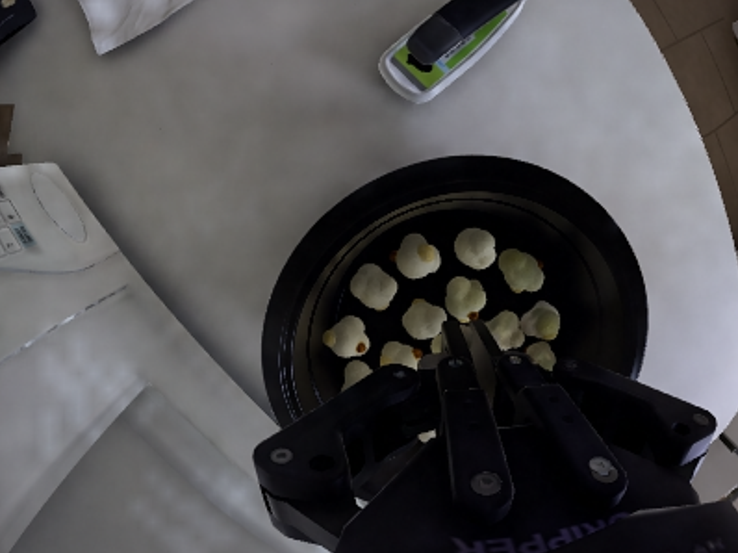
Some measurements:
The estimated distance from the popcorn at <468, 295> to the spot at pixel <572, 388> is 3.0 inches.
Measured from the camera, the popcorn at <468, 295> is 6.9 inches away.
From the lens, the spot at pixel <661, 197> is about 8.8 inches away.
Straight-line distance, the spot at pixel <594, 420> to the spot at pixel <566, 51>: 8.9 inches.
